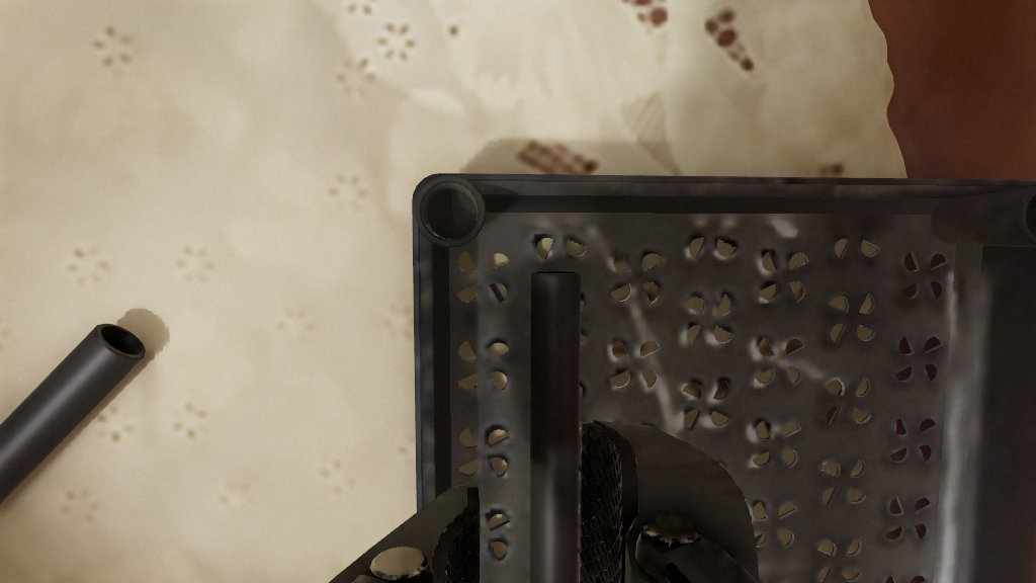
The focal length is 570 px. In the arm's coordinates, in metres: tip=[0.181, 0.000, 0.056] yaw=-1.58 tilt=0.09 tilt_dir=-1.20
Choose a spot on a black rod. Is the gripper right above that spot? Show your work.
Black rod: at (45, 405)
Spot straight below the gripper: (516, 456)
Error right in the picture ≈ -0.122 m
Error up in the picture ≈ 0.022 m
Picture right, in the arm's axes = (cos(yaw), sin(yaw)) = (cos(-1.58), sin(-1.58)) = (-0.009, -1.000)
Picture up, in the arm's axes = (-sin(yaw), cos(yaw)) = (1.000, -0.009)
Move = error right · picture right + error up · picture up = -0.122 · (-0.009, -1.000) + 0.022 · (1.000, -0.009) = (0.023, 0.122) m
Target = tip + move = (0.181, 0.000) + (0.023, 0.122) = (0.204, 0.122) m
Length of the move = √(0.023² + 0.122²) = 0.124 m
Lined up (within 0.02 m)? 0.124 ≥ 0.02, so no
